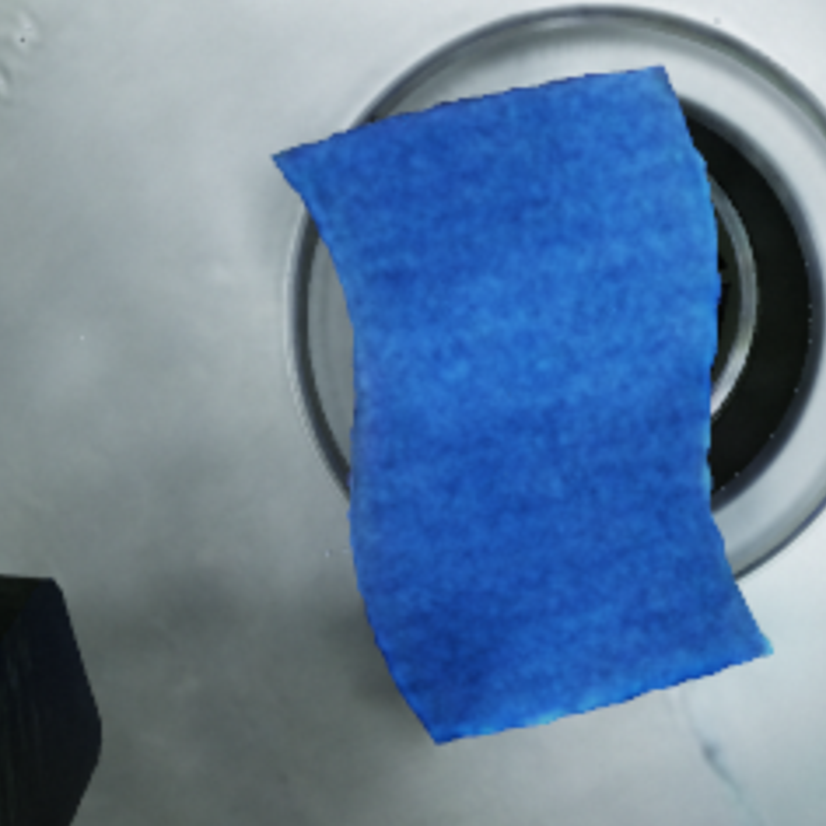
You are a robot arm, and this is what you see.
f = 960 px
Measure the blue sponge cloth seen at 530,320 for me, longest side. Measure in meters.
I'd guess 0.111 m.

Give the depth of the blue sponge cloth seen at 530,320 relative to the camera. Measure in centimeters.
Maybe 16.1 cm.

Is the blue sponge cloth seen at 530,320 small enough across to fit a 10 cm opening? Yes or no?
Yes

